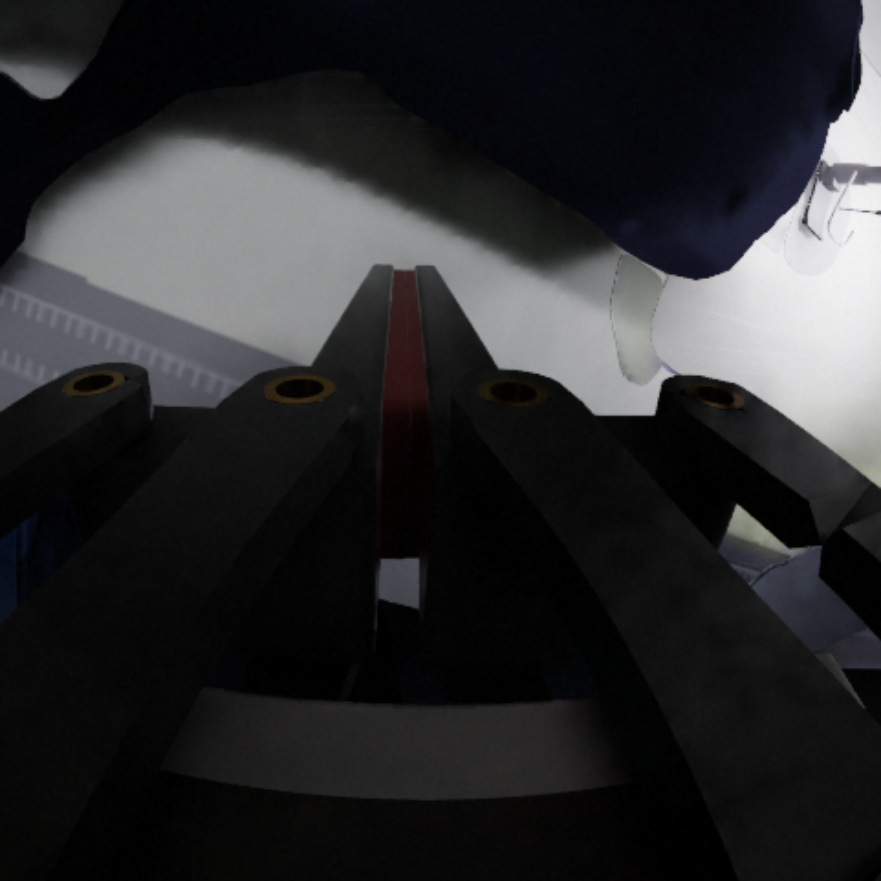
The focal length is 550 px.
Taken left-right from the claw, the point at (804, 315) is located 172 mm right.
Along the camera's viewing axis, the point at (804, 315) is 181 mm out.
